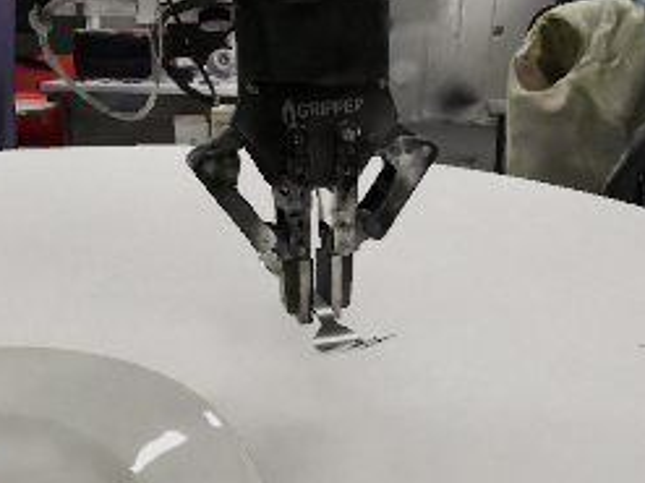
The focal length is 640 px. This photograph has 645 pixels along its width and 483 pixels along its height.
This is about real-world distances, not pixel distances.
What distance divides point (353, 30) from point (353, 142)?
2.15 inches

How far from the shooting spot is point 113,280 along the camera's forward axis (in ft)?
1.550

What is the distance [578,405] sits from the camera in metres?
0.330

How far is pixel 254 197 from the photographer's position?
72.0 cm

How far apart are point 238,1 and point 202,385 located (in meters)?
0.192

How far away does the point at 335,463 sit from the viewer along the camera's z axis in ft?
0.916

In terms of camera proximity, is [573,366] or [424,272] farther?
[424,272]

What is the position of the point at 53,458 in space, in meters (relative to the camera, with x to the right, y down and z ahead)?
(-0.112, 0.090, 0.259)

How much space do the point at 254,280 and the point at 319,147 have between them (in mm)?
190

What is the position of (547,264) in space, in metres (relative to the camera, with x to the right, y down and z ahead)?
(0.182, 0.020, 0.532)

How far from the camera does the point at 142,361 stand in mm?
359

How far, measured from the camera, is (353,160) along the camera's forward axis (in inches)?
12.43

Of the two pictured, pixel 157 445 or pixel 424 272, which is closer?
pixel 157 445

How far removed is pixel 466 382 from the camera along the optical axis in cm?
34.9

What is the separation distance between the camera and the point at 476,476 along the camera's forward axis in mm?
274

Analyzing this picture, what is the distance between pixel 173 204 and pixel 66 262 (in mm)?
188
